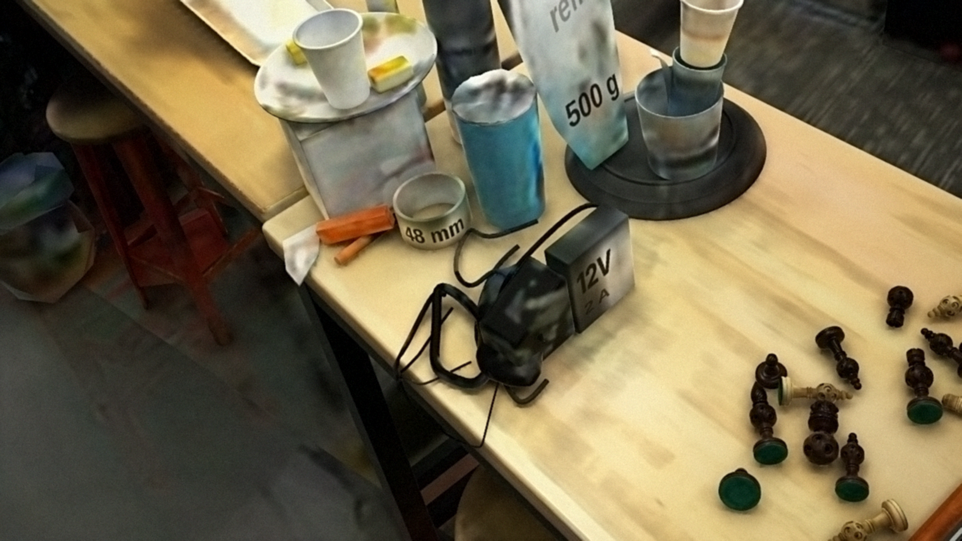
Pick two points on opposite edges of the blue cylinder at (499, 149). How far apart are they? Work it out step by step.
Actual size ≈ 8.9 cm
Opposite edges: (466, 159), (540, 137)
Size in pixels = √((540 - 466)² + (159 - 137)²) = 77 px
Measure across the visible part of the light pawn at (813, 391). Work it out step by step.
Actual size ≈ 6.2 cm
Opposite edges: (778, 391), (844, 391)
Size in pixels = 844 - 778 = 66 px
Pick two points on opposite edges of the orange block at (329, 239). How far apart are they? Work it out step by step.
Actual size ≈ 14.5 cm
Opposite edges: (285, 267), (384, 205)
Size in pixels = √((384 - 285)² + (267 - 205)²) = 117 px
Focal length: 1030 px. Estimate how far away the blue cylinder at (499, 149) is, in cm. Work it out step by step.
Distance from the camera = focal length · actual size / size in pixels = 1030 · 8.9 / 77 = 119.1 cm
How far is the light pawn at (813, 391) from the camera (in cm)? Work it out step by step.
Distance from the camera = focal length · actual size / size in pixels = 1030 · 6.2 / 66 = 96.8 cm
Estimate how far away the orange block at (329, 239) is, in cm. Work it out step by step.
Distance from the camera = focal length · actual size / size in pixels = 1030 · 14.5 / 117 = 127.6 cm
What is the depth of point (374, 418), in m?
1.607
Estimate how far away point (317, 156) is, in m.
1.220
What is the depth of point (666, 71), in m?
1.167
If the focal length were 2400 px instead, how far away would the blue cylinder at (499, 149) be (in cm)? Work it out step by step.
Distance from the camera = focal length · actual size / size in pixels = 2400 · 8.9 / 77 = 277.4 cm
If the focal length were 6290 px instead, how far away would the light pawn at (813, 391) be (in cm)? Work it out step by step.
Distance from the camera = focal length · actual size / size in pixels = 6290 · 6.2 / 66 = 590.9 cm
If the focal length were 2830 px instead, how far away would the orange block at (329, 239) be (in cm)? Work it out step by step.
Distance from the camera = focal length · actual size / size in pixels = 2830 · 14.5 / 117 = 350.7 cm
